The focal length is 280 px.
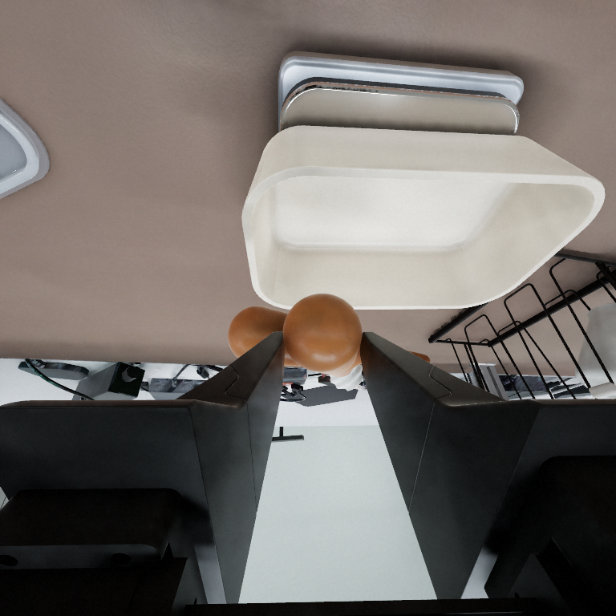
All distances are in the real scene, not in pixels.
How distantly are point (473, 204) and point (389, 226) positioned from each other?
0.06 metres

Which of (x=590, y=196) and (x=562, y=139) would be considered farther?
(x=562, y=139)

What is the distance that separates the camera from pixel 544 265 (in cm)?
33.8

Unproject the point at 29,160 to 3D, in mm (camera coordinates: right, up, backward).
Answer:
(-199, 106, -199)

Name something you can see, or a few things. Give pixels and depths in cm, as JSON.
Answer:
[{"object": "beige rectangular container", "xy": [446, 232], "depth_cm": 24.0}, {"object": "orange-brown branching toy", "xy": [329, 325], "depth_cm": 9.2}, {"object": "black wire cup rack", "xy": [545, 299], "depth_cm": 40.4}]

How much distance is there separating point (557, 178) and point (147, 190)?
0.28 meters

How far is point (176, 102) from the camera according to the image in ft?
0.59

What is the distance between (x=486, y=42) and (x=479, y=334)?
1.415 feet

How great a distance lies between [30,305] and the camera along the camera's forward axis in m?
0.36

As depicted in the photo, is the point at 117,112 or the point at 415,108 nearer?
the point at 415,108

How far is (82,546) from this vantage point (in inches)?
1.34

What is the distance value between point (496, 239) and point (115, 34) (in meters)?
0.28

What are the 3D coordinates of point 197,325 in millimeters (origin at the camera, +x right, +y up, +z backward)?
(-168, -26, -424)

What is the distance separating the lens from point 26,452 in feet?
0.12

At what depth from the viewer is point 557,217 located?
0.17m

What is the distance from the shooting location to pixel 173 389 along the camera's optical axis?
637mm

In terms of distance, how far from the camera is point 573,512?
3.5cm

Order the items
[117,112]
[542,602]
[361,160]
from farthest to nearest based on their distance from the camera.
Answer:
[117,112], [361,160], [542,602]
